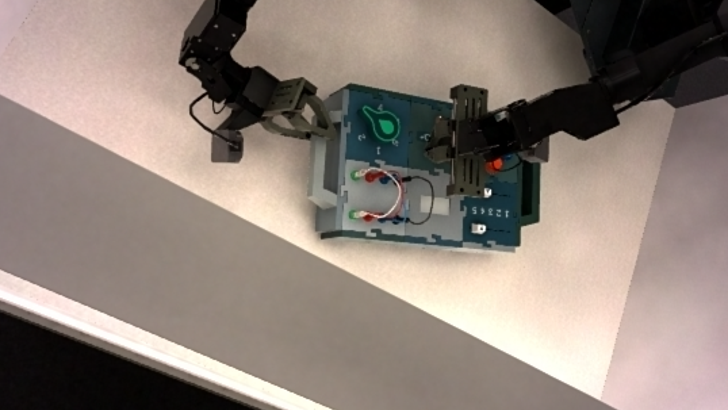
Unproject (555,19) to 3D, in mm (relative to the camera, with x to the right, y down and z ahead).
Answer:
(351, -339, 1285)

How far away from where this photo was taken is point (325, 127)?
95.9cm

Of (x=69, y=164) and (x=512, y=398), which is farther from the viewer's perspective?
(x=512, y=398)

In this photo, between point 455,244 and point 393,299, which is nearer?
point 393,299

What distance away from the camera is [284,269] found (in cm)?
53.5

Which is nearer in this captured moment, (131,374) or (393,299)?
(393,299)

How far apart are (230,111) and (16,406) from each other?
935mm

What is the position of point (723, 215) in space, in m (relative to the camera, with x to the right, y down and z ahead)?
(0.612, 0.019, 1.192)

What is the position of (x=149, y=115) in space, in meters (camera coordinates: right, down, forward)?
(-0.290, -0.121, 0.946)

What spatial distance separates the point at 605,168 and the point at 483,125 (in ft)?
1.796

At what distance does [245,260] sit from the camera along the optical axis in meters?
0.522

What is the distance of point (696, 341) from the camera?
44.52 inches

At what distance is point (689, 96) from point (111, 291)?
2.491 metres

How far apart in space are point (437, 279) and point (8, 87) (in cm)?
67.1

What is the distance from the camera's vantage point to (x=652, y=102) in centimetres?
137.9

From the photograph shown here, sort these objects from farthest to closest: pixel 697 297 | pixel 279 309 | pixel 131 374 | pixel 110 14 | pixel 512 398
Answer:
1. pixel 131 374
2. pixel 697 297
3. pixel 110 14
4. pixel 512 398
5. pixel 279 309

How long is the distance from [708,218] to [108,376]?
4.218ft

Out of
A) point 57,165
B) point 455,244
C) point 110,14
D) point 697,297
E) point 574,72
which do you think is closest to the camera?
point 57,165

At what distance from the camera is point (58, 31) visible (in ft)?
2.968

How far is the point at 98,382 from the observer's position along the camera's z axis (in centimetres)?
156.8

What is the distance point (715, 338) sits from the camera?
1103 mm

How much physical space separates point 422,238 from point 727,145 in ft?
2.052

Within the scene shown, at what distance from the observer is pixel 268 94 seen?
908mm
